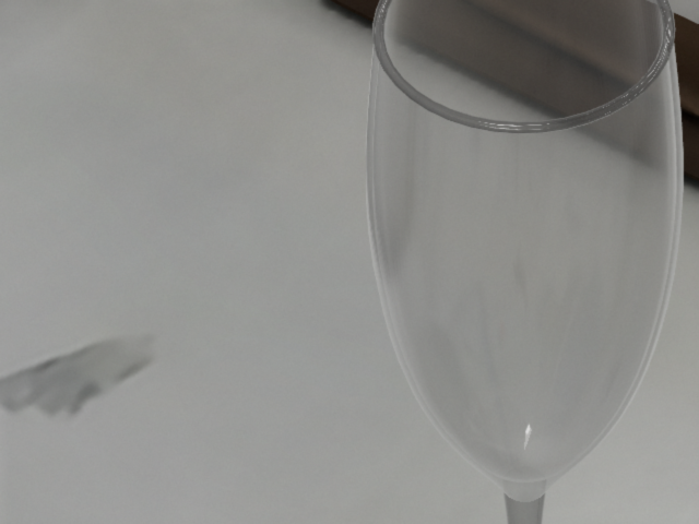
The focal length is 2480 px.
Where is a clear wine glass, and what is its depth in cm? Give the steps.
Position in the image: (563, 165)
Edges: (372, 262), (676, 262)
Size in pixels = 676 − 372 = 304 px
Real size ≈ 5.8 cm
Depth = focal length × real size / size in pixels = 2480 × 5.8 / 304 = 47.3 cm
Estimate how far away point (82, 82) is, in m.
0.759
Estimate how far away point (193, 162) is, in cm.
73.3
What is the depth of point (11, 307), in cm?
69.8
